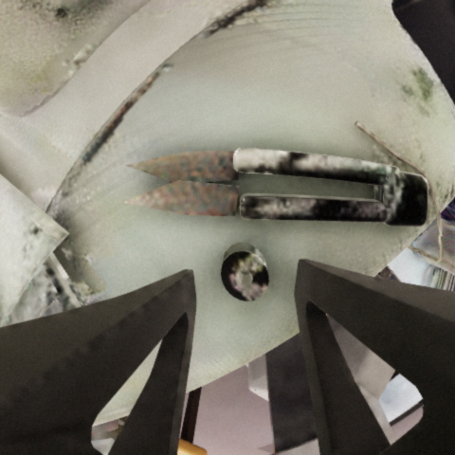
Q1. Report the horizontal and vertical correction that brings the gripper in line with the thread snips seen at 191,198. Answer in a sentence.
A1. Correction is 0.017 m to the left and 0.026 m up.

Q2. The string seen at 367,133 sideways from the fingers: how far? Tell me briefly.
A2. 0.041 m to the right.

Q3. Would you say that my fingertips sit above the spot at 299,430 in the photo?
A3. Yes.

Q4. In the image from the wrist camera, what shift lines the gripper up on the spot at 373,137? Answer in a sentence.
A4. Shift it 0.044 m to the right and 0.048 m up.

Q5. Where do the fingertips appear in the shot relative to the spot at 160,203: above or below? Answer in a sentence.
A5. In the shot, the fingertips are below the spot at 160,203.

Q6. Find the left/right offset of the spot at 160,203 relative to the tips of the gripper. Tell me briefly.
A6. Roughly 0.027 m to the left for the spot at 160,203.

